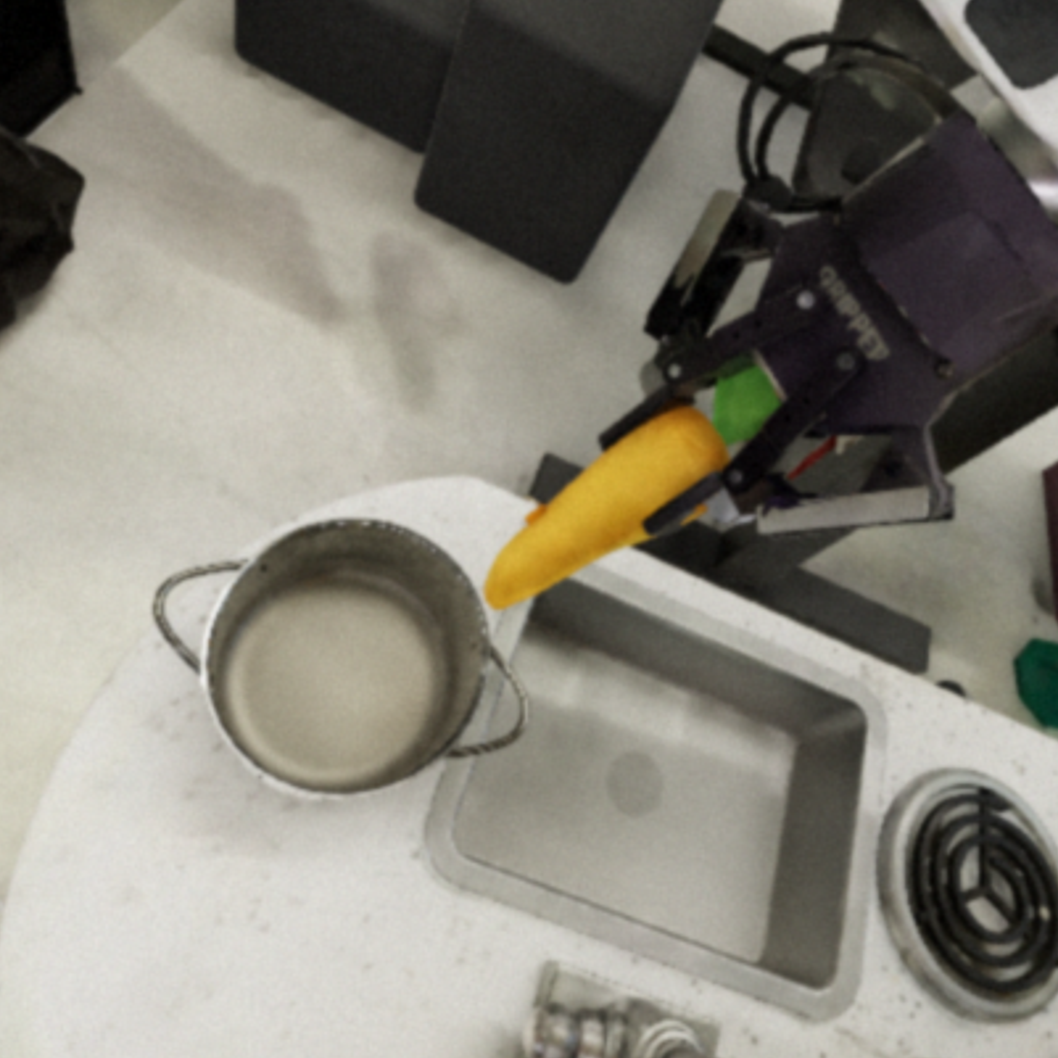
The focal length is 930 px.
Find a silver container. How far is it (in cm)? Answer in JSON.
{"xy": [391, 663], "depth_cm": 49.1}
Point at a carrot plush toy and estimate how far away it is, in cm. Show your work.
Location: (674, 460)
Endpoints: (601, 456), (648, 516)
Size in the image = √((648 - 601)² + (516 - 456)²) = 76 px
True size ≈ 3.0 cm
Depth = focal length · true size / size in the image = 930 · 3.0 / 76 = 36.7 cm
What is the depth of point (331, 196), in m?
1.308
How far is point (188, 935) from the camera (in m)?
0.408
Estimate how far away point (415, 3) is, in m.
1.208
